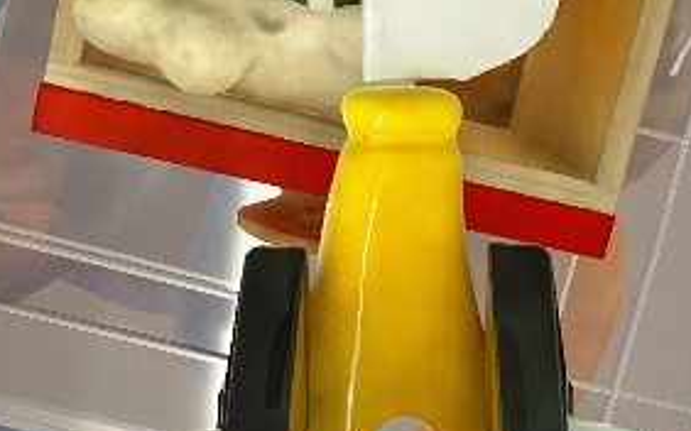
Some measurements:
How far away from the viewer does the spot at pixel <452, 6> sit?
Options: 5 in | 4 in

5 in

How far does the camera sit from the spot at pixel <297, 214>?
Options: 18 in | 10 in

10 in

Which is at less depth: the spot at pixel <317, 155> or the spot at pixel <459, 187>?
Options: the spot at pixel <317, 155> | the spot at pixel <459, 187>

the spot at pixel <459, 187>

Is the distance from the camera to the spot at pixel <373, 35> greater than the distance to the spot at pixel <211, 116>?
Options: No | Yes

No

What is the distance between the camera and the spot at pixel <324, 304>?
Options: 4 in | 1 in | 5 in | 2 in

5 in

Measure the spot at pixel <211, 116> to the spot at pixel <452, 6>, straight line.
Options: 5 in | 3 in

3 in

